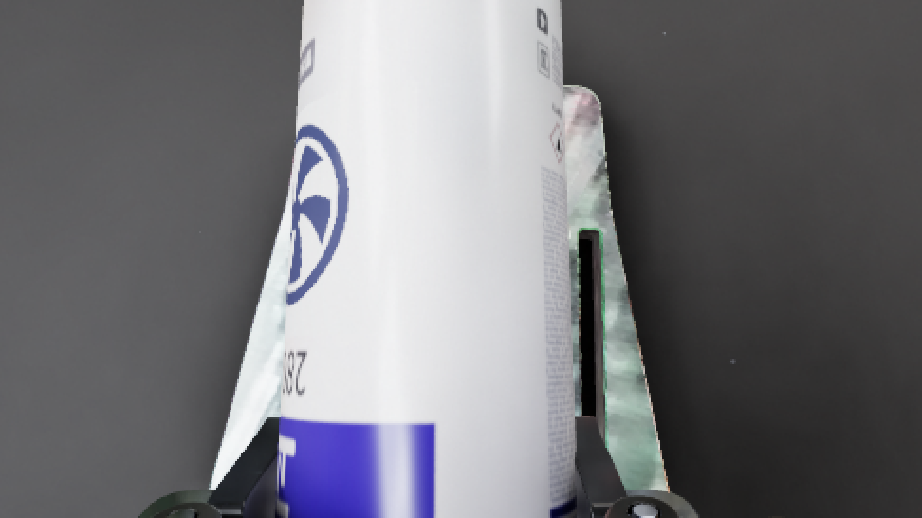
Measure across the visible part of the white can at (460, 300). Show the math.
Actual size ≈ 5.5 cm
Endpoints: (286, 291), (570, 307)
Apparent size = sqrt((570 - 286)^2 + (307 - 291)^2) = 284 px
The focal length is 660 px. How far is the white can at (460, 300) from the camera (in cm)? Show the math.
Distance = focal length * actual size / apparent size = 660 * 5.5 / 284 = 12.8 cm
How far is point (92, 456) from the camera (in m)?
0.267
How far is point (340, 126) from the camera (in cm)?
12.5
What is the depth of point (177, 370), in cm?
27.5
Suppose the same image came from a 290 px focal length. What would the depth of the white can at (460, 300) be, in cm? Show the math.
Distance = focal length * actual size / apparent size = 290 * 5.5 / 284 = 5.6 cm
